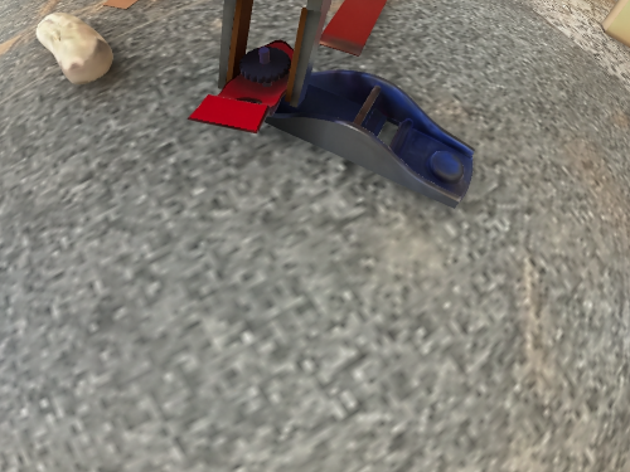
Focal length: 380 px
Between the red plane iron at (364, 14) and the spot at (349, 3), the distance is 2 centimeters.
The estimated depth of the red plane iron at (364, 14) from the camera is 26 centimeters.
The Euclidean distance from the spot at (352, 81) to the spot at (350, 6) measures 11 centimeters.
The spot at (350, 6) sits 26 centimeters from the camera.
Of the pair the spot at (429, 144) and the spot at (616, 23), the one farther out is the spot at (616, 23).
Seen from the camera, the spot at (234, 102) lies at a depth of 15 centimeters.
